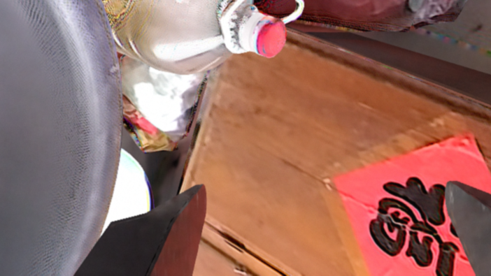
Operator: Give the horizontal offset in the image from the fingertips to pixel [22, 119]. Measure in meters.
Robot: left by 0.163 m
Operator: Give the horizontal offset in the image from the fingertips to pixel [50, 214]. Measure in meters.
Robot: left by 0.151 m
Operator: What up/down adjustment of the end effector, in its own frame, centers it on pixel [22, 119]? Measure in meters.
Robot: down by 0.032 m
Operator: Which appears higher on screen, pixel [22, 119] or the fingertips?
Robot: pixel [22, 119]
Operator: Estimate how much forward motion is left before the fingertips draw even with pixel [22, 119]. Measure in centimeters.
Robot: 16.9 cm
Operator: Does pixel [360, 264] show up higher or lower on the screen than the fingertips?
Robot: lower
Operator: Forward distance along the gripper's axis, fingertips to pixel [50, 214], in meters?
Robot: 0.163 m
